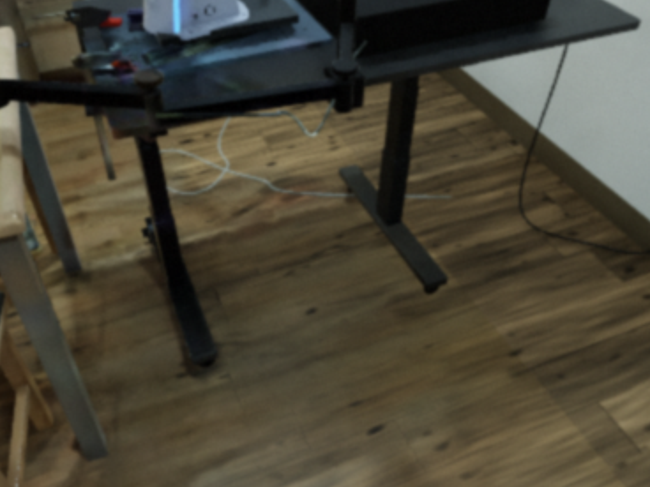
1. How much distance lies between pixel (x=106, y=76) and pixel (x=258, y=76), point to point?
(a) 0.31 meters
(b) 0.66 meters
a
2. Compared with pixel (x=258, y=76), is pixel (x=355, y=272) farther from the camera?
(a) No
(b) Yes
b
3. In the actual world, pixel (x=354, y=205) is how far from pixel (x=152, y=106)?
(a) 4.39 meters
(b) 7.80 meters
(c) 2.47 meters
(d) 1.39 meters
d
4. What's the camera's distance to pixel (x=152, y=106)?
(a) 0.45 meters
(b) 0.86 meters
b
5. For this image, determine the depth of pixel (x=145, y=150).
(a) 2.59 meters
(b) 1.45 meters
(c) 4.62 meters
b
6. Give me the depth of pixel (x=354, y=205).
(a) 6.82 meters
(b) 2.21 meters
(c) 3.21 meters
(d) 4.68 meters
b
7. Which one is closer to the lens, pixel (x=106, y=76) or pixel (x=264, y=198), in this image?
(a) pixel (x=264, y=198)
(b) pixel (x=106, y=76)
b
